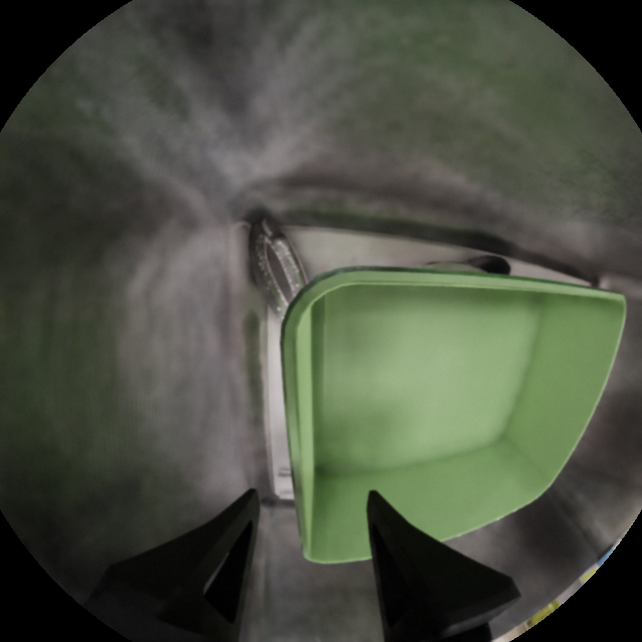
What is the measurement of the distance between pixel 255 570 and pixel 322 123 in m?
0.393

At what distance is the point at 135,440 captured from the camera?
6.9 centimetres

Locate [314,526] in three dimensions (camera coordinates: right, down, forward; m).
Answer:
(-0.006, 0.176, 0.171)

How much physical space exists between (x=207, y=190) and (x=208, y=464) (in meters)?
0.168

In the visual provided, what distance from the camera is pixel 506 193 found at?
0.110m

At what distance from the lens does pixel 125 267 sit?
6.6 centimetres

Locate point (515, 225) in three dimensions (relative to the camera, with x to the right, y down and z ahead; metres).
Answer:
(0.183, -0.090, 0.181)

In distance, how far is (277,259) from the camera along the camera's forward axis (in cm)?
20.8

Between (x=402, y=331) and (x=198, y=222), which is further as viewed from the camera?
(x=402, y=331)

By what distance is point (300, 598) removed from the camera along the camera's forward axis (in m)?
0.167

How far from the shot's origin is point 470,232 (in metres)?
0.207

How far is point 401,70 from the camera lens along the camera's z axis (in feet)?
0.128

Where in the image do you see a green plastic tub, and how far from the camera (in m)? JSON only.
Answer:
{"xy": [522, 364], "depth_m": 0.224}

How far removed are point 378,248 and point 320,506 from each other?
241 mm

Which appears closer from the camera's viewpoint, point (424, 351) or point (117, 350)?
point (117, 350)

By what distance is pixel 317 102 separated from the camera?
0.197 ft

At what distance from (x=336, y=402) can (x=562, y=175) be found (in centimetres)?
22.4

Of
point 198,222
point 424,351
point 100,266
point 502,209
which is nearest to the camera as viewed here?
point 100,266
